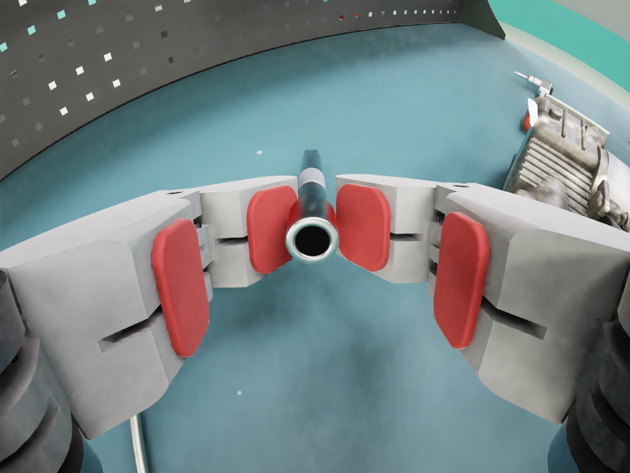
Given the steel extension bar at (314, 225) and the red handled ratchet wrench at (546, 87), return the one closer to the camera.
the steel extension bar

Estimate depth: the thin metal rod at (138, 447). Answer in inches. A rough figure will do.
around 4 in

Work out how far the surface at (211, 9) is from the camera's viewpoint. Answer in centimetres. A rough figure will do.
around 31 cm

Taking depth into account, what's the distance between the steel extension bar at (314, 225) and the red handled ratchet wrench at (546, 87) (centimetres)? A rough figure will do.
around 48 cm

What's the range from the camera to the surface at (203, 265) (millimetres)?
around 96 mm

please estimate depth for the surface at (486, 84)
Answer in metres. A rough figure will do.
around 0.36 m

